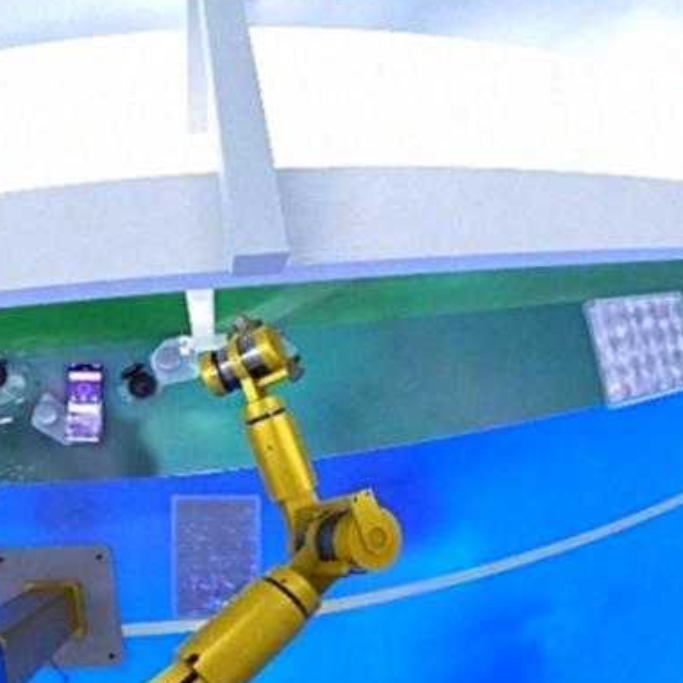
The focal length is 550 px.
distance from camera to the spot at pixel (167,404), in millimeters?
1083 mm.
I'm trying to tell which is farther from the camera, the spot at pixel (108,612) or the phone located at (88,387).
The spot at pixel (108,612).
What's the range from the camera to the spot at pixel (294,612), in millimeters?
529 mm.
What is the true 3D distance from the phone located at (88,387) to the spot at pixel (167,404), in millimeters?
171 mm.
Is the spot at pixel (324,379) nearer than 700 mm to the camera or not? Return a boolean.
False
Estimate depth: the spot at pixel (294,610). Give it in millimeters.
529 mm.
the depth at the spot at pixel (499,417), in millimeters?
1268 mm.
